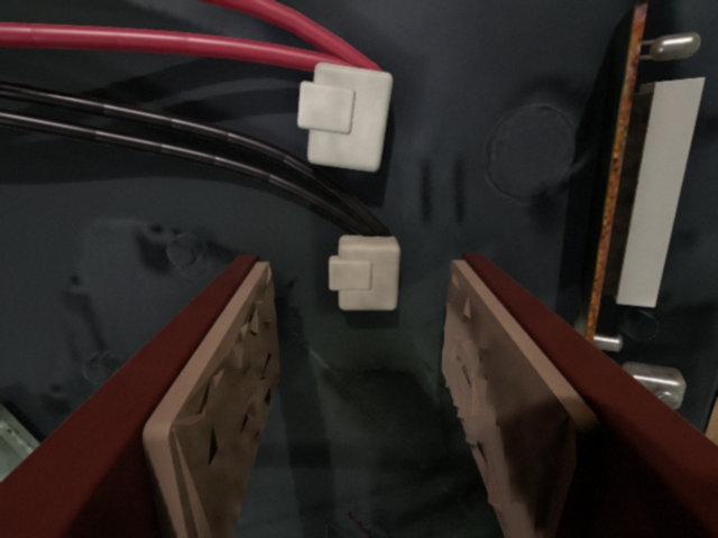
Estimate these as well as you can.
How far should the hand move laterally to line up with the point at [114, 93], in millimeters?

43 to the left

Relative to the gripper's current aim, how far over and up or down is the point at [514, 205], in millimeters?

31 to the right, then 17 up

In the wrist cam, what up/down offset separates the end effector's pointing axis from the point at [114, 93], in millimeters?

38 up

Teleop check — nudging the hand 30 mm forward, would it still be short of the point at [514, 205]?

Nope

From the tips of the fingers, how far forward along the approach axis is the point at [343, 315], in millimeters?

14

